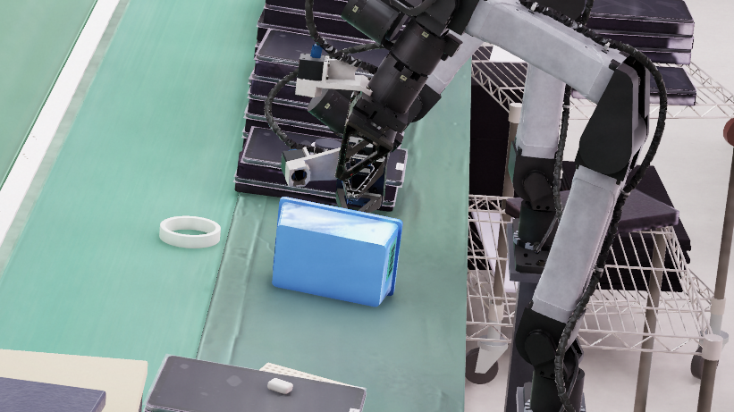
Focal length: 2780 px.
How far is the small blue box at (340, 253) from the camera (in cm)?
384.8
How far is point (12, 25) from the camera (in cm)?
491.0
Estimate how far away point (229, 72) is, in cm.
472.7
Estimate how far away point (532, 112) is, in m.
3.870
